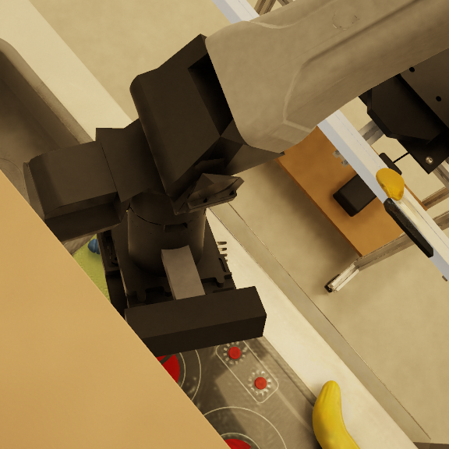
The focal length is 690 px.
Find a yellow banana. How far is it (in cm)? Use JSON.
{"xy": [323, 426], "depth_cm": 62.6}
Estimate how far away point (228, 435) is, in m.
0.632
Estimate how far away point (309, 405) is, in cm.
65.3
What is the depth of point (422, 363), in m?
1.415
